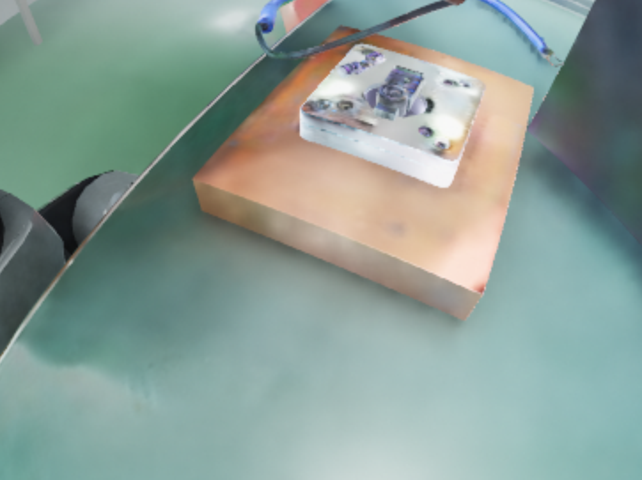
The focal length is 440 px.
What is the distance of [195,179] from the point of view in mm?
176

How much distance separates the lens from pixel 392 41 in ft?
0.806

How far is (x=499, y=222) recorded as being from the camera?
16.7 centimetres

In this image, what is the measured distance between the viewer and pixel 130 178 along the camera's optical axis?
13.11 inches

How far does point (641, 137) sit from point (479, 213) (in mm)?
80

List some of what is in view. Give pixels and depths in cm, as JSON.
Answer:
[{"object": "black cable", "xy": [348, 39], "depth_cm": 21.9}, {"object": "electronic component", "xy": [396, 103], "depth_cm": 17.5}, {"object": "orange-brown square slab", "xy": [291, 190], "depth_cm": 17.2}]

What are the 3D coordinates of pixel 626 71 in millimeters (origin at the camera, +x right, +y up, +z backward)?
(123, 72, -143)

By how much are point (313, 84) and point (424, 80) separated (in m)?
0.055

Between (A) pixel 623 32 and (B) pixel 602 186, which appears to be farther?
(B) pixel 602 186

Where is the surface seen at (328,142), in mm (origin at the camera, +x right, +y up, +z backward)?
(4, 41, -185)

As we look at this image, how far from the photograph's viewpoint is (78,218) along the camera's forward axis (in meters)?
0.316

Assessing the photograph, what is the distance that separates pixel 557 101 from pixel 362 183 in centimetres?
10.2

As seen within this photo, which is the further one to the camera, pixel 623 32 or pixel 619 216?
pixel 619 216

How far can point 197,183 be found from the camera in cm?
17.7

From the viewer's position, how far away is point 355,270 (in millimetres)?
173

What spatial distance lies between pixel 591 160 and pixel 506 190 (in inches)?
1.87

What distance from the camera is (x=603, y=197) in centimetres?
17.6

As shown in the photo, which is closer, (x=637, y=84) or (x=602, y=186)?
(x=637, y=84)
